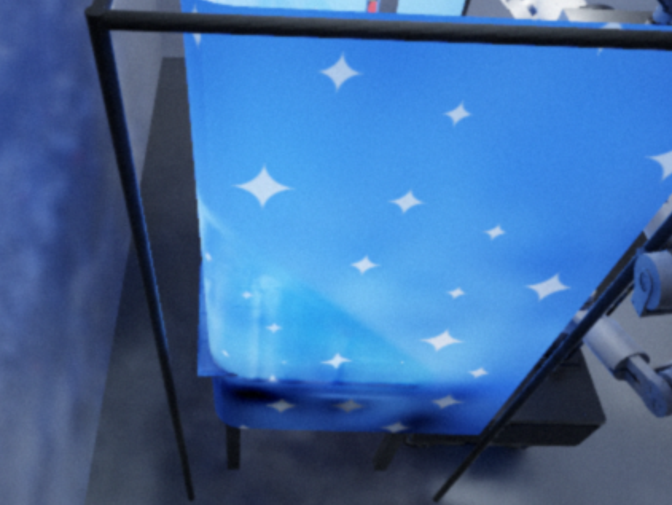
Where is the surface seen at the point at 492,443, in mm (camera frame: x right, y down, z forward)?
(458, 574, 1836)

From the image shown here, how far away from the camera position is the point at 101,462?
1851 mm

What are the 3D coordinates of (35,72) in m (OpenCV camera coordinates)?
(-0.687, -0.409, 1.322)

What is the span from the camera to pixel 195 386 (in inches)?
81.45

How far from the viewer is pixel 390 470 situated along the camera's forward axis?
6.503 ft

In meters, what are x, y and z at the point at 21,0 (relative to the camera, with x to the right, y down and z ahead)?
(-0.670, -0.533, 1.234)

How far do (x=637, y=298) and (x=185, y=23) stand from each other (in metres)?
0.779

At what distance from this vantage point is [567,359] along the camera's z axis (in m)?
1.789

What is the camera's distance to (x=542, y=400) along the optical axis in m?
1.756

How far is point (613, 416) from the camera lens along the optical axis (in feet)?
7.322

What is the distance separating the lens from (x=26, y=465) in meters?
1.273

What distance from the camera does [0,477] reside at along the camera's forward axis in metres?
1.133

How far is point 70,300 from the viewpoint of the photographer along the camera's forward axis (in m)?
1.605
